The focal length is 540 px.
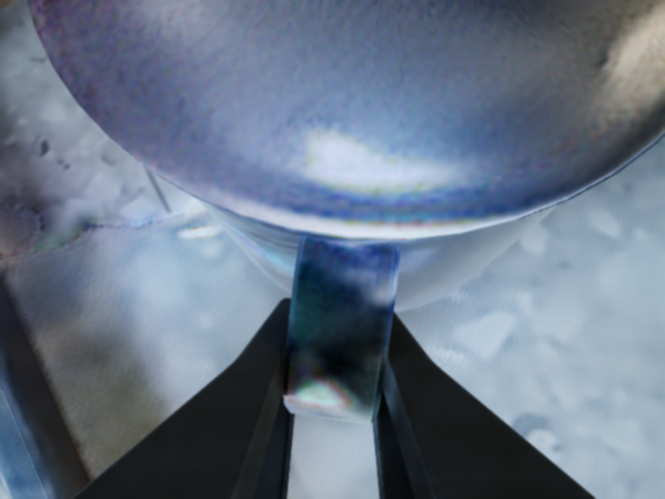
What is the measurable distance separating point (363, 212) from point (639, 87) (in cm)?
4.5

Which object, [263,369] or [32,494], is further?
[32,494]

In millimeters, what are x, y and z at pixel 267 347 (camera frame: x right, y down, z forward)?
(-12, 18, 97)

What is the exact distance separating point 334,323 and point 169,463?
0.119 ft

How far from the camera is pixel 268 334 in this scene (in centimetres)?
10.3

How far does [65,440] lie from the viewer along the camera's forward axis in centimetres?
19.1

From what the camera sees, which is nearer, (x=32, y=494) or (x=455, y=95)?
(x=455, y=95)

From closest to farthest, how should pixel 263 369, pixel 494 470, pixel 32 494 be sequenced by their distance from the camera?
1. pixel 494 470
2. pixel 263 369
3. pixel 32 494

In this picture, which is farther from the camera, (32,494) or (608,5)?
(32,494)

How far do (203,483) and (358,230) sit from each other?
3.7 cm

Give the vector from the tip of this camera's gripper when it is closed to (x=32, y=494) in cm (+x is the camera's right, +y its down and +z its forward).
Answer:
(-9.3, 5.9, 3.9)

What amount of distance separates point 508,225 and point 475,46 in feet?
0.11

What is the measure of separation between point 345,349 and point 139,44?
5.9 centimetres

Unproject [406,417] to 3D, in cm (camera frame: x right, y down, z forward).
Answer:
(1.1, 2.4, 7.7)

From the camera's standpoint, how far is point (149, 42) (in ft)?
0.27

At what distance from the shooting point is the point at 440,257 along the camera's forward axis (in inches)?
4.19

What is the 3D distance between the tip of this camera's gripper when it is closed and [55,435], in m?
0.12

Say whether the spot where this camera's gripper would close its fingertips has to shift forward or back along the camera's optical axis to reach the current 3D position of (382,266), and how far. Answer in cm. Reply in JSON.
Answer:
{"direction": "back", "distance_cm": 3.6}

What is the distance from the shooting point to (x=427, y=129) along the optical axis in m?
0.08

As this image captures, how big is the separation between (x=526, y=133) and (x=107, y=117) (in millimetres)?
62

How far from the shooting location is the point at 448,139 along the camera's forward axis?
0.250 feet

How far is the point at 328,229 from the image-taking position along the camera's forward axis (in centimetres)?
7.6

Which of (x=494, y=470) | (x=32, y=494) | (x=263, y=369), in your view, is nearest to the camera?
(x=494, y=470)

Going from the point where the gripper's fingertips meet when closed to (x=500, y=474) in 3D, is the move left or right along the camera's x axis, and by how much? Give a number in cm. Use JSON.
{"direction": "right", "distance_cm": 1.9}

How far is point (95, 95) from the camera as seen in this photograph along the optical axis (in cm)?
8.2

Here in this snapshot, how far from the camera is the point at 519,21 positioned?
79 mm

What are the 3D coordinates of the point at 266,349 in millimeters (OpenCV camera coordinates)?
(-12, 18, 96)
